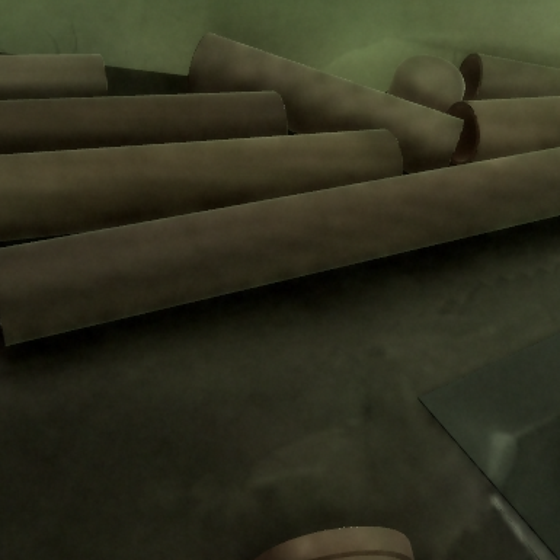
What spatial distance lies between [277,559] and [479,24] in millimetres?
259

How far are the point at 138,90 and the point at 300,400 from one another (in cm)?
15.3

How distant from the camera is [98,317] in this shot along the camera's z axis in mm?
194

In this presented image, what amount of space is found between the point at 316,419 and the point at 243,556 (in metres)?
0.04

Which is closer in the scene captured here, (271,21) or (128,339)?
(128,339)

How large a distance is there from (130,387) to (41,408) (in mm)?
23

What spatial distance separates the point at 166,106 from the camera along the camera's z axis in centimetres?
23.9

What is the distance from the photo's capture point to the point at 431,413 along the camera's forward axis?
8.12 inches

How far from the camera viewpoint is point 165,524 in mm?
173

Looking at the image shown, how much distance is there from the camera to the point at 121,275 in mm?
191

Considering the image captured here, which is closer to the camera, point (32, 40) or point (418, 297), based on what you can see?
point (418, 297)

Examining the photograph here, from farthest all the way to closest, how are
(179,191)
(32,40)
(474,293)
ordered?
(32,40), (474,293), (179,191)

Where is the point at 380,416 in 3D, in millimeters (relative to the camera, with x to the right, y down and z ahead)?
(29, 39, 203)

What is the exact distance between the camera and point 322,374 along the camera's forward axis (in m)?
0.21

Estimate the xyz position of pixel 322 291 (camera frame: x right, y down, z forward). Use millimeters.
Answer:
(14, 4, 231)

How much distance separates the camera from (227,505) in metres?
0.18

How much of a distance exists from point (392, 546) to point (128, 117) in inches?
6.22

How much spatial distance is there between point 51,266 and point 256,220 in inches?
2.35

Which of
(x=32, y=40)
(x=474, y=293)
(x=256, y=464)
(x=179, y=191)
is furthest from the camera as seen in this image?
(x=32, y=40)

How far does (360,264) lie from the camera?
242 millimetres

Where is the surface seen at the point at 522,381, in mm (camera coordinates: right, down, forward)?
(75, 32, 219)

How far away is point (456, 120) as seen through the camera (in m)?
0.27

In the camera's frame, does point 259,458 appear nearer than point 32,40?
Yes
